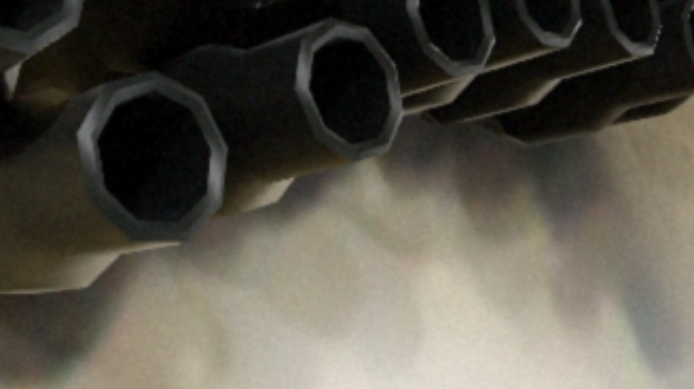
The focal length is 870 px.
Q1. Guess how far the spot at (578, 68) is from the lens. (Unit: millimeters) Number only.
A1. 162

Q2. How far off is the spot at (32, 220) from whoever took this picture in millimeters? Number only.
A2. 91

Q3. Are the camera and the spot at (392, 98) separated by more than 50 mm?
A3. Yes

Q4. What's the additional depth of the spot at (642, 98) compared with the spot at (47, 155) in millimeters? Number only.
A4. 97

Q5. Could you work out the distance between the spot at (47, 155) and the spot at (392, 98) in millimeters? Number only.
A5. 46

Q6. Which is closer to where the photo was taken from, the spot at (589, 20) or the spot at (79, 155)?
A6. spot at (79, 155)

